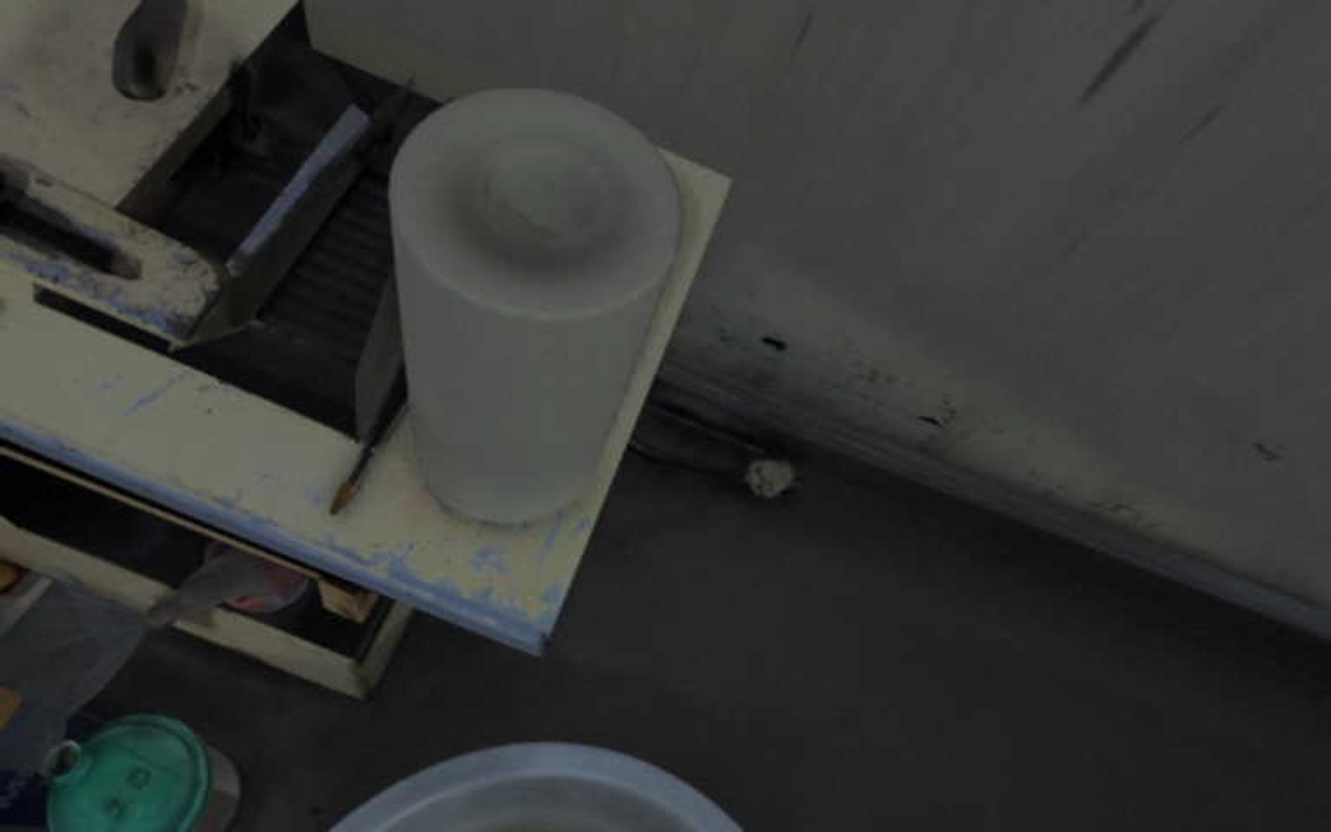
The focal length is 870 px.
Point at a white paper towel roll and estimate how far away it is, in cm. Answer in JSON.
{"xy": [505, 422], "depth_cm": 33.8}
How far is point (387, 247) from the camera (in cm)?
55.2
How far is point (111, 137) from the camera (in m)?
0.496
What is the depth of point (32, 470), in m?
0.654
